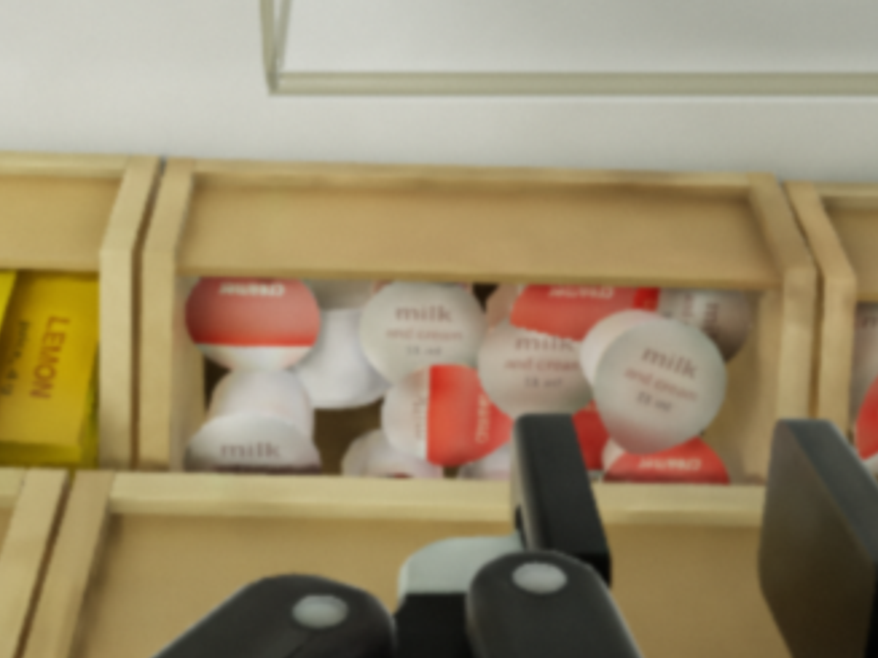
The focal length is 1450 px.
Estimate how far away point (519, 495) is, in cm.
15.0
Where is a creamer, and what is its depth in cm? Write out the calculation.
Position in the image: (404, 320)
Endpoints: (360, 330), (485, 334)
Size in pixels = √((485 - 360)² + (334 - 330)²) = 125 px
True size ≈ 3.3 cm
Depth = focal length · true size / size in pixels = 1450 · 3.3 / 125 = 38.3 cm
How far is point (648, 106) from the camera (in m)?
0.38
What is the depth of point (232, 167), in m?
0.38
